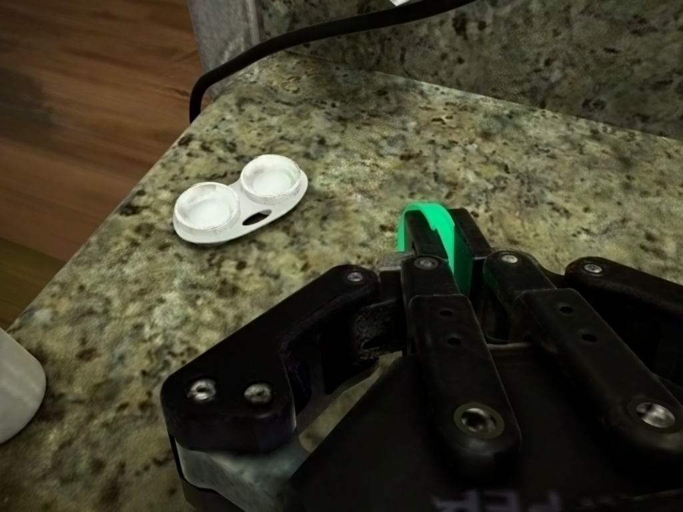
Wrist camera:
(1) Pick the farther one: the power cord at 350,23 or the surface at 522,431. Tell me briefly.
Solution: The power cord at 350,23, I'd say.
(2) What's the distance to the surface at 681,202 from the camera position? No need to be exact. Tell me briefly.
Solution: Depth: 0.24 m.
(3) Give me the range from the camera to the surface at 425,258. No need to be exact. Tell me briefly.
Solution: Approximately 0.13 m.
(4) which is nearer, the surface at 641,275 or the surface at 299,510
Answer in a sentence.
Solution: I'd say the surface at 299,510.
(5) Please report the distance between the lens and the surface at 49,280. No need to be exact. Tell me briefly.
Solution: 1.22 m from the camera.
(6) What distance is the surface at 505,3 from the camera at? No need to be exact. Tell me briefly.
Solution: 0.25 m from the camera.
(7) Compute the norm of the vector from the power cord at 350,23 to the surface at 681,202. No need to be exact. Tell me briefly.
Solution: 0.18 m or so.
